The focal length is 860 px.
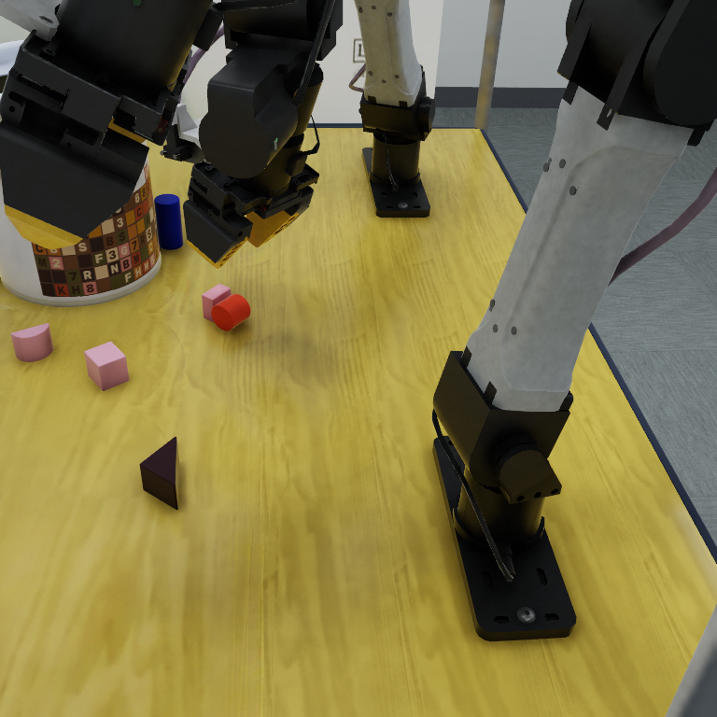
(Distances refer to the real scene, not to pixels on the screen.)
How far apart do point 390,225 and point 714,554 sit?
0.57 m

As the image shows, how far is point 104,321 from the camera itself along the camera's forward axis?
873 millimetres

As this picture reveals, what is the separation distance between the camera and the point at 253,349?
84.5cm

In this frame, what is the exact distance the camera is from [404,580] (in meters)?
0.62

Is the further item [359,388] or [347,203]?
[347,203]

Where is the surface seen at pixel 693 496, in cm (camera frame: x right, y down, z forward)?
(68.3, 28.1, 175.6)

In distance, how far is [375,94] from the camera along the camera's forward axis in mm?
1028

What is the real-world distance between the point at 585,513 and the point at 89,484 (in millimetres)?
398

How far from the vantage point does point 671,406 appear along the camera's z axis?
1.99 meters

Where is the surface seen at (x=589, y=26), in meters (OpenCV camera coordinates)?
(0.125, -0.180, 0.465)

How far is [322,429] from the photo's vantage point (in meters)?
0.75

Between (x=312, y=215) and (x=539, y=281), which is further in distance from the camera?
(x=312, y=215)

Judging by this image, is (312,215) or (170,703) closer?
(170,703)

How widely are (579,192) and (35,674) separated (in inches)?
17.65

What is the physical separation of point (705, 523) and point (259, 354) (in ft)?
3.96

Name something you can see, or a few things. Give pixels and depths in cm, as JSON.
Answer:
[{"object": "dark brown triangle block", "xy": [165, 478], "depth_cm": 65.7}, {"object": "pink half circle block", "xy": [35, 347], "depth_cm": 80.6}, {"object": "pink cube", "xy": [112, 360], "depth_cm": 77.3}, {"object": "red cylinder block", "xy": [226, 316], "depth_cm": 85.4}]

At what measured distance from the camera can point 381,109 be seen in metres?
1.04

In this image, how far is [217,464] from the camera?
713mm
